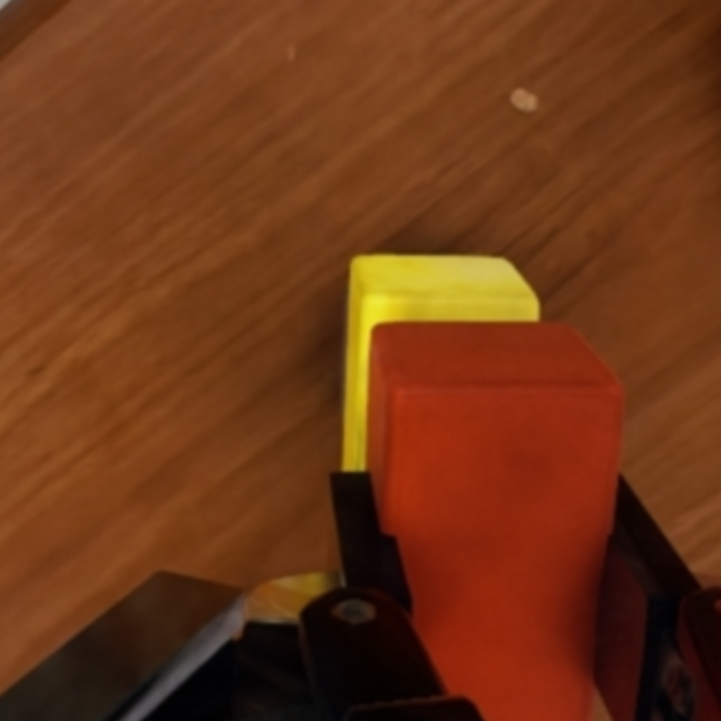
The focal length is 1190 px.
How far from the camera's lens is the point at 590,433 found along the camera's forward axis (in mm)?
146

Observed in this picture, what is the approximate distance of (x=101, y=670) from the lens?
0.105 m

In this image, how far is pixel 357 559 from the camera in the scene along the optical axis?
0.465ft

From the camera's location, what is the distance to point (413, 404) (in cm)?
14.3

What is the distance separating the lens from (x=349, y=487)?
0.529ft

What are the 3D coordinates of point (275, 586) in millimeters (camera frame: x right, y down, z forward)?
(-10, 27, 140)

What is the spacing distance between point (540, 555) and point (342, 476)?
1.17 inches

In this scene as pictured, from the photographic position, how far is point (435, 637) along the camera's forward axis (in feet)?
0.503

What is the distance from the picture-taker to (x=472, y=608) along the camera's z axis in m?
0.152

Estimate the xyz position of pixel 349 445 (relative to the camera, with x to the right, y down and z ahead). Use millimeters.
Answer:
(-2, 16, 215)

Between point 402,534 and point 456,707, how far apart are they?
4.7 centimetres

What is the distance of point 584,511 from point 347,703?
5.1 centimetres

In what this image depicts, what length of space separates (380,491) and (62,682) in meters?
0.056

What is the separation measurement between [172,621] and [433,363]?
5.1cm

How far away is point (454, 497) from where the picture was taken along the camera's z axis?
147mm

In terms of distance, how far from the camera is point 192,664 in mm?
112

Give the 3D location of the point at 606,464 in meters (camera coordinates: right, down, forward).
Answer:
(0.030, 0.013, 0.147)
